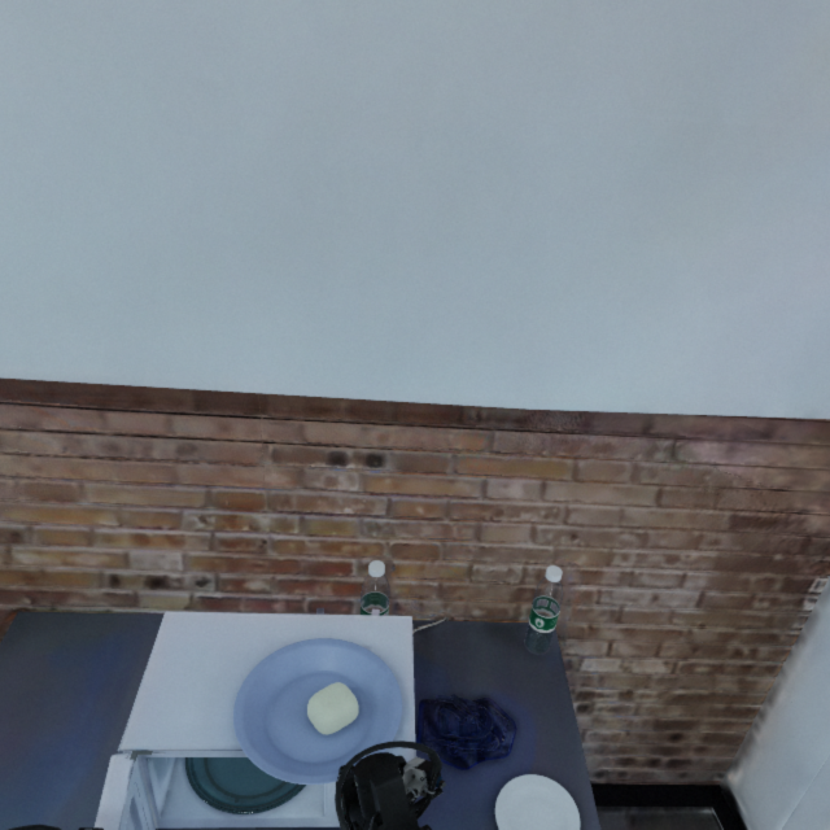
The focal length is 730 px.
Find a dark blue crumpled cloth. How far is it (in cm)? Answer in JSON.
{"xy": [457, 739], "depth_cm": 145.8}
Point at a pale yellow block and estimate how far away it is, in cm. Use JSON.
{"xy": [327, 719], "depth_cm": 115.5}
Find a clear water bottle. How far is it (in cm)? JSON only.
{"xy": [544, 636], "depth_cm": 162.3}
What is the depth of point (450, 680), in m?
1.587
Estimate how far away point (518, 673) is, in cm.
161.7
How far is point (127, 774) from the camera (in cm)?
109.1
